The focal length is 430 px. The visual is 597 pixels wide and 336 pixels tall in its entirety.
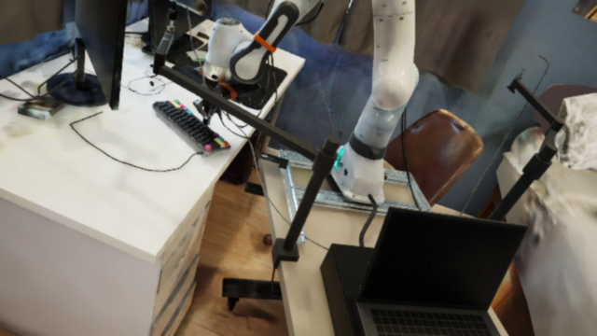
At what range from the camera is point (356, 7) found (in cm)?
201.9

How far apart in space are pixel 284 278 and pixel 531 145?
5.716 feet

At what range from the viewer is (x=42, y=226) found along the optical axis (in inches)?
45.00

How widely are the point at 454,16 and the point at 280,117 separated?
107.6cm

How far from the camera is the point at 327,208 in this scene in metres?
1.31

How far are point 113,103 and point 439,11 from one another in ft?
5.08

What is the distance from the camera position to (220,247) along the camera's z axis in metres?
2.04

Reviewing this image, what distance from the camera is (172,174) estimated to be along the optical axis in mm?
1239

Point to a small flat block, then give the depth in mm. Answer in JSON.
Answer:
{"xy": [31, 109], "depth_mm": 1241}

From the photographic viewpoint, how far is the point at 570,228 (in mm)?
1670

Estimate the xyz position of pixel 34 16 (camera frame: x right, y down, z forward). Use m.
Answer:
(-0.804, -0.462, 1.308)

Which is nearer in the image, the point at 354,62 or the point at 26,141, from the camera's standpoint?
the point at 26,141

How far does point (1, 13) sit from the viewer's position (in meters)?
1.20

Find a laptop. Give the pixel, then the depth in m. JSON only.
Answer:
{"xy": [403, 291], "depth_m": 0.920}

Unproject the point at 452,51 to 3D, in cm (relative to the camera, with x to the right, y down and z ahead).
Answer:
(76.4, -57.5, 212.2)

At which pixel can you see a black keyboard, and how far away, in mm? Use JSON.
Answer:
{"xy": [208, 141], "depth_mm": 1355}

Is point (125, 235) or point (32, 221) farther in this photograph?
point (32, 221)

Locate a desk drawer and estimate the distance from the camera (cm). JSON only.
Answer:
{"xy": [179, 251], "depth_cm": 126.0}

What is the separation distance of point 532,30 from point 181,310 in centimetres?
203.4

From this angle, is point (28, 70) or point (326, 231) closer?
point (326, 231)

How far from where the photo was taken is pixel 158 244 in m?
1.03
